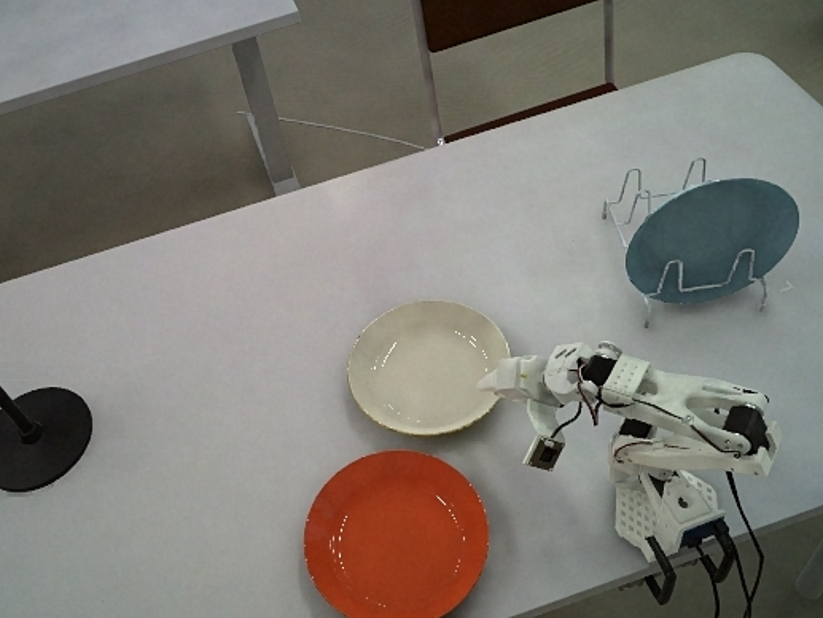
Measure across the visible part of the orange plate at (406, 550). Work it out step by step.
True span ≈ 19.9 cm
Opposite edges: (304, 534), (488, 534)
Span in the image = 488 - 304 = 184 px
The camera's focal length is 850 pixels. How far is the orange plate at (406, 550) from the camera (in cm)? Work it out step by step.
Depth = focal length * true span / span in the image = 850 * 19.9 / 184 = 91.9 cm
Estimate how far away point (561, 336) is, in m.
1.084
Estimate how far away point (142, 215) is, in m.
2.430
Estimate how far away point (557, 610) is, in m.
1.560
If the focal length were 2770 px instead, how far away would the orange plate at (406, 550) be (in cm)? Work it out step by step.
Depth = focal length * true span / span in the image = 2770 * 19.9 / 184 = 299.6 cm
